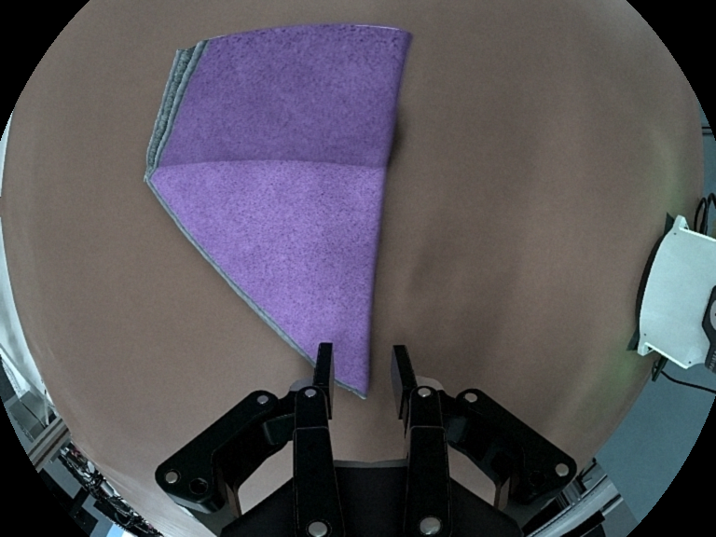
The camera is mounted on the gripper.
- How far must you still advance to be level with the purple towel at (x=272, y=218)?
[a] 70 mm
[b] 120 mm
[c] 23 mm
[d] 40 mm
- [c]
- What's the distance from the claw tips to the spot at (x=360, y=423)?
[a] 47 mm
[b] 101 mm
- [b]
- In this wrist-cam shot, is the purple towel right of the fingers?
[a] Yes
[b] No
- [b]
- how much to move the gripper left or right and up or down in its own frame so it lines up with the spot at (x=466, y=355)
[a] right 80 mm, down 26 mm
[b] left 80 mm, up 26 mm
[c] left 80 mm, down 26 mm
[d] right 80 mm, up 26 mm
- [a]
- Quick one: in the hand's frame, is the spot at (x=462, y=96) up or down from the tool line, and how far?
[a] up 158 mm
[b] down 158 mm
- [a]
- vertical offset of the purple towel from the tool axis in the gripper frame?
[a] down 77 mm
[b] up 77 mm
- [b]
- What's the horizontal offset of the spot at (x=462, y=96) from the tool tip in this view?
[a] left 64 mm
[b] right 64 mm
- [b]
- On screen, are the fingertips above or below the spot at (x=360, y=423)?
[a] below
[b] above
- [b]
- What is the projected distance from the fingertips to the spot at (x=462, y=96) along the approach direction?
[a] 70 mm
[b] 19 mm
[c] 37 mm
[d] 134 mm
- [c]
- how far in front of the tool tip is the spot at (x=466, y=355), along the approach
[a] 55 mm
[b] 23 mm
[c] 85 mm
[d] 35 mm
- [d]
